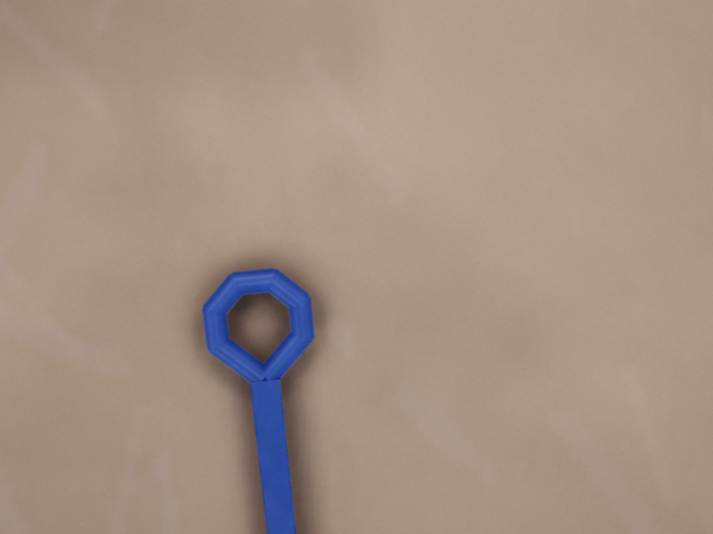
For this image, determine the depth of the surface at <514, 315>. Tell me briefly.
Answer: Depth: 18.2 cm.
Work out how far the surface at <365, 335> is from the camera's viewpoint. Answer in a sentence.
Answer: It's about 17.9 cm away.
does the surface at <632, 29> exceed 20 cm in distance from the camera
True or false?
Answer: false
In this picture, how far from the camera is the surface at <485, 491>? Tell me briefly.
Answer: Roughly 19.1 cm from the viewpoint.
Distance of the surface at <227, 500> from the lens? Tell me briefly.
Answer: Approximately 18.3 cm.
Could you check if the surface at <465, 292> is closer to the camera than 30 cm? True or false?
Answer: true
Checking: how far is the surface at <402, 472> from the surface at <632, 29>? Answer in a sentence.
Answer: That's roughly 11.0 cm.
